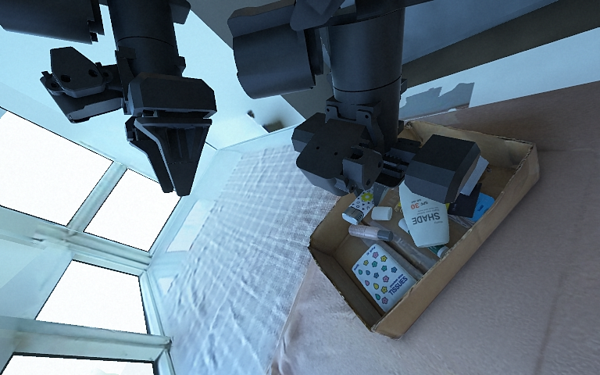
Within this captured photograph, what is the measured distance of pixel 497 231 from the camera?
0.274 meters

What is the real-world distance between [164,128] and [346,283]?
305mm

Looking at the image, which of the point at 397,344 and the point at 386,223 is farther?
the point at 386,223

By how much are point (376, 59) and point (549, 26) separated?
5.467ft

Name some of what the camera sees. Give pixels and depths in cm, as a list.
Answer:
- white patterned cylinder (353, 212): 28.0 cm

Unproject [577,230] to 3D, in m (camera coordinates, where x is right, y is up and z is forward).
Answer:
(0.277, -0.043, 0.229)

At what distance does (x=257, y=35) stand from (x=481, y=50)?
173.7cm

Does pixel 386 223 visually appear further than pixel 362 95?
Yes

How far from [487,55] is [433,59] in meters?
0.351

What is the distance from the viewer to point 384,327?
0.260m

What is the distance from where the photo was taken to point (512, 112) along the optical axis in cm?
32.7

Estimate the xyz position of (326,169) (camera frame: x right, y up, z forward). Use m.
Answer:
(0.021, 0.015, 0.187)

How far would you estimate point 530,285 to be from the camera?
0.234 meters

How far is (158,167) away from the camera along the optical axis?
294 millimetres

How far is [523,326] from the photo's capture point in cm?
22.4

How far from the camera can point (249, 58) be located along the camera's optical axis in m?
0.178

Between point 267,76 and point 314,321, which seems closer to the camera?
point 267,76

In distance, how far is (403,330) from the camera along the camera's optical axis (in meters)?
0.282
